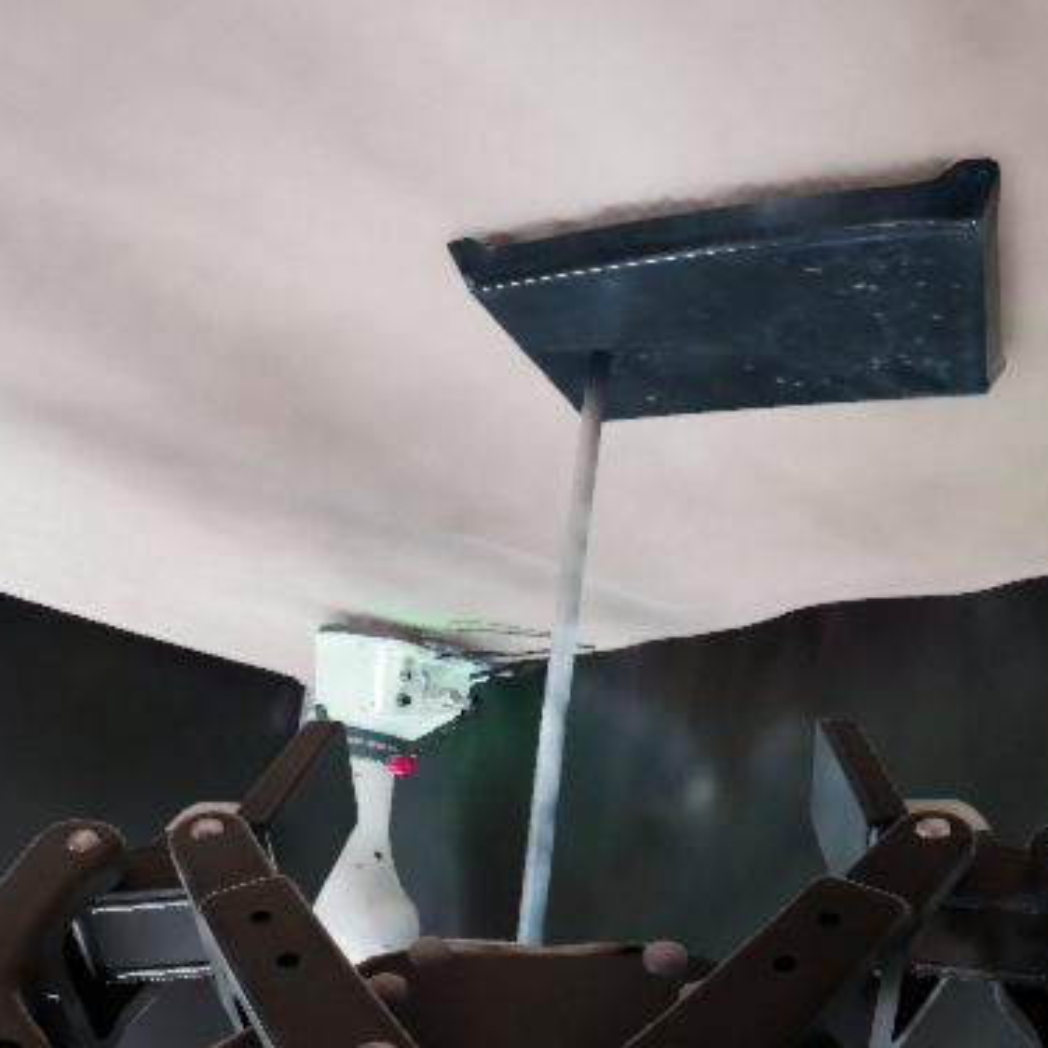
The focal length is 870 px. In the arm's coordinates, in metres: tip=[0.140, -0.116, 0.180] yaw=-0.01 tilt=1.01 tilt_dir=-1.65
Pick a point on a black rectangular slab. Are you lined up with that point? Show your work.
Black rectangular slab: at (881, 272)
Going straight down, the gripper lands at: (676, 54)
Error right in the image ≈ 0.078 m
Error up in the image ≈ -0.069 m
Image right, in the arm's axes = (cos(yaw), sin(yaw)) = (cos(-0.01), sin(-0.01)) = (1.000, -0.010)
Image up, in the arm's axes = (-sin(yaw), cos(yaw)) = (0.010, 1.000)
Move = error right * image right + error up * image up = 0.078 * (1.000, -0.010) + (-0.069) * (0.010, 1.000) = (0.077, -0.070) m
Target = tip + move = (0.140, -0.116) + (0.077, -0.070) = (0.217, -0.186) m
Length of the move = sqrt(0.077^2 + (-0.070)^2) = 0.104 m
Lined up (within 0.02 m)? 0.104 >= 0.02, so no
